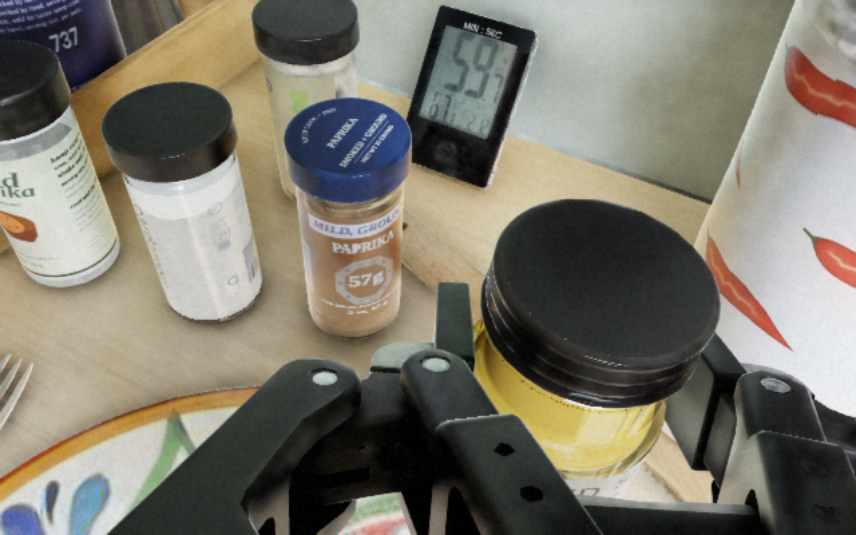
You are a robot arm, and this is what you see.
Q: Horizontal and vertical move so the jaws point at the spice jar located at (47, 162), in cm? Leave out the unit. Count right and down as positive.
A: (-19.4, -0.3)
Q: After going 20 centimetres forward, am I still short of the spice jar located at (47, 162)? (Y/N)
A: N
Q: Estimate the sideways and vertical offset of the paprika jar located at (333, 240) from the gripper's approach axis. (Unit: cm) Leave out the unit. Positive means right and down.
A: (-6.9, 2.3)
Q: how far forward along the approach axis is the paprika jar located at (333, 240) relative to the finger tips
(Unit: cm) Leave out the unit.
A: 12.5
